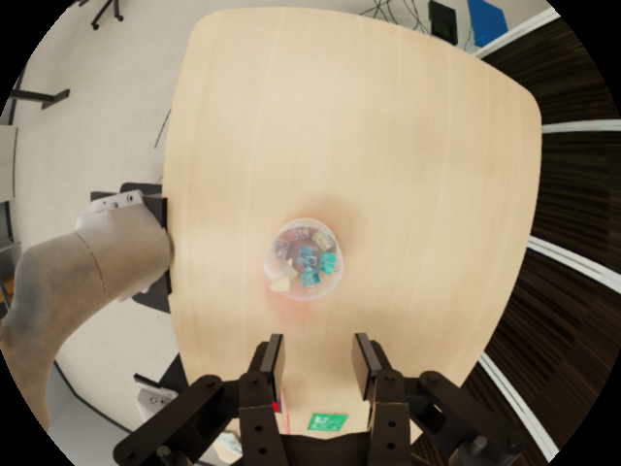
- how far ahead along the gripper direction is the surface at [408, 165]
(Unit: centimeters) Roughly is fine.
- 20 cm.
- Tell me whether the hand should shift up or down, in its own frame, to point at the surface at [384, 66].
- Up.
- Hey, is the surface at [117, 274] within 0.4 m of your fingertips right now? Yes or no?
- Yes.
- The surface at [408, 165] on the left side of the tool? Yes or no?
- No.
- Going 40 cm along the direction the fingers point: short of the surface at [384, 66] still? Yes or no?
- No.
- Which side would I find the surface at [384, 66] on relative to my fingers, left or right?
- Right.
